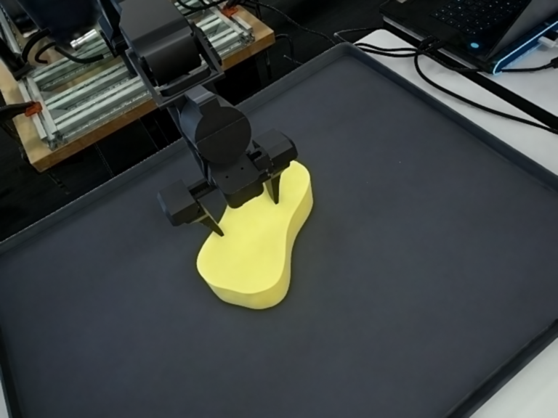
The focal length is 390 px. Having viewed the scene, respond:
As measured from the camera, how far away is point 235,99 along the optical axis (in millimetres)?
1110

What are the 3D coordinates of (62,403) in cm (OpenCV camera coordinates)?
(-29.2, 26.2, 53.1)

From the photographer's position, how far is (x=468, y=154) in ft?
2.13

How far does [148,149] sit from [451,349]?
1294 millimetres

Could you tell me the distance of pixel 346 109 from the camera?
744 mm

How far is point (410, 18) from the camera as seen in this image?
0.81 meters

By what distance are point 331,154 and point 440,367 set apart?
1.222ft

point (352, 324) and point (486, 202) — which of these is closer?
point (352, 324)

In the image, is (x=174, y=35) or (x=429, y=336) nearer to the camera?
(x=174, y=35)

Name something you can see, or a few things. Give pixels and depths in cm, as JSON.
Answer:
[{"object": "black cable", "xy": [463, 99], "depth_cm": 70.5}]

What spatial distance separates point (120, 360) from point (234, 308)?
173 millimetres

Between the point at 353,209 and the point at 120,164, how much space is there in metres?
1.12

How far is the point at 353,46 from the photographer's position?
80.4 cm

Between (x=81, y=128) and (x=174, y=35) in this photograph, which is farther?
(x=81, y=128)

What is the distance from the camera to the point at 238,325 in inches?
21.77

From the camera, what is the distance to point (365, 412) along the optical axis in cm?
47.3

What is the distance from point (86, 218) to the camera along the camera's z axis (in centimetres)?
69.6

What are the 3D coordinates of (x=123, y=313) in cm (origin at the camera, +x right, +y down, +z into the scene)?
(-23.1, 15.5, 58.9)
